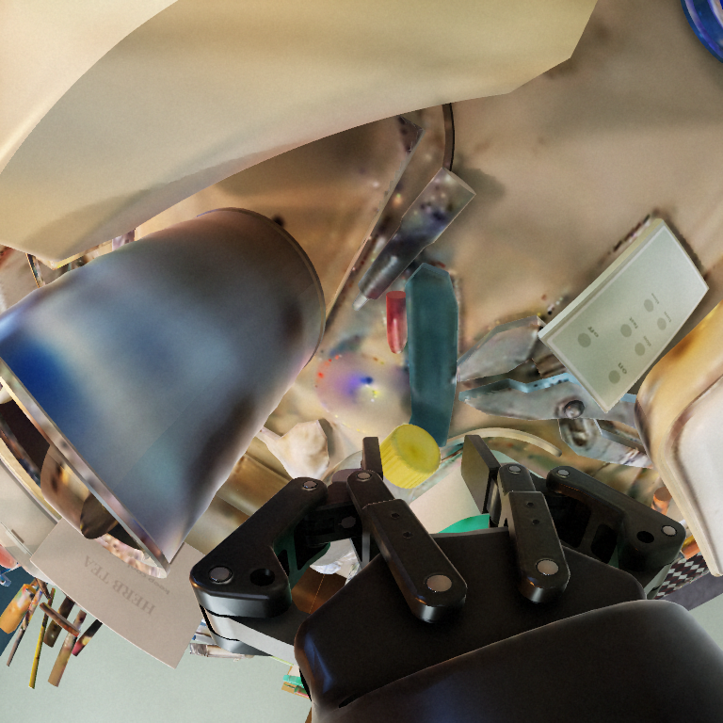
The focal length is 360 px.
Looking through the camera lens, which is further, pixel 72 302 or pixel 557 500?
pixel 557 500

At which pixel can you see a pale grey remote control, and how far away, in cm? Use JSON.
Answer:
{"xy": [622, 346], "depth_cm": 12.7}

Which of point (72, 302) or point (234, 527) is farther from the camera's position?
point (234, 527)

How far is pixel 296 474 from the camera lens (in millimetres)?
233

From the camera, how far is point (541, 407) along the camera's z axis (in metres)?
0.159

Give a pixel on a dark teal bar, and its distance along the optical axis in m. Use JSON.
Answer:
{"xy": [440, 374], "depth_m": 0.170}

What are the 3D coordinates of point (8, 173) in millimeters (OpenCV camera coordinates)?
(-69, -36, 37)

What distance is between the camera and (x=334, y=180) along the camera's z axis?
0.131 m

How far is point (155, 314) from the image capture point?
83 millimetres

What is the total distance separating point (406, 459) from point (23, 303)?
0.166 metres

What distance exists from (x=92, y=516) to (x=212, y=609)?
0.166ft

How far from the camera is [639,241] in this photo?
0.111 metres

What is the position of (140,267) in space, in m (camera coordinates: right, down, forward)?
(-0.066, -0.028, 0.090)

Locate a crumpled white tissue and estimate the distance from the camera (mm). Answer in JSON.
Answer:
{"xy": [297, 445], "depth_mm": 224}

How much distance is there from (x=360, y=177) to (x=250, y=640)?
154 millimetres

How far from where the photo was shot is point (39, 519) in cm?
14.9

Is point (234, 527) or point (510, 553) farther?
point (234, 527)

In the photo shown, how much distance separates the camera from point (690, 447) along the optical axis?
10.2 centimetres

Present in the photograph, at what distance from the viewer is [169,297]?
89mm

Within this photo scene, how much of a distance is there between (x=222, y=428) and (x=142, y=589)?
153 mm
